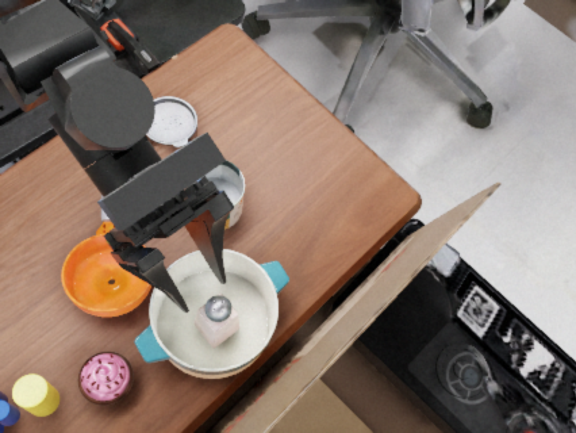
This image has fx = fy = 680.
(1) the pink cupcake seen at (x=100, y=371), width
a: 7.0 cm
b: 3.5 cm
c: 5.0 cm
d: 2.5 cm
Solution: c
